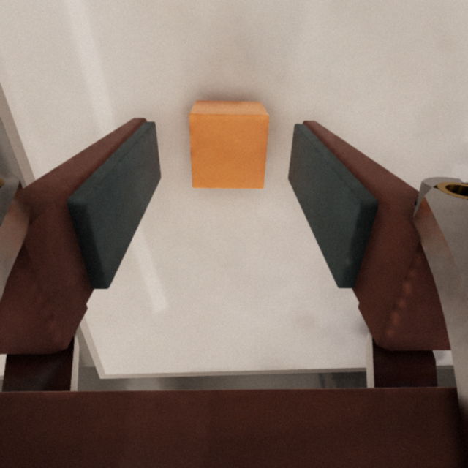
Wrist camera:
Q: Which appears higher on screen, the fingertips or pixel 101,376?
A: The fingertips.
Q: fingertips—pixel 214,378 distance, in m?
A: 0.186 meters.
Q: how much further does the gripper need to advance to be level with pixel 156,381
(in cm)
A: 3.4 centimeters.
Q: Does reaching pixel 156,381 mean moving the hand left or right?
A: Left.
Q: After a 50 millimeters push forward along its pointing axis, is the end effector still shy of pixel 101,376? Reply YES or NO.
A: NO.
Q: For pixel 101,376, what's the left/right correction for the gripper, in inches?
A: Left 3.7 inches.
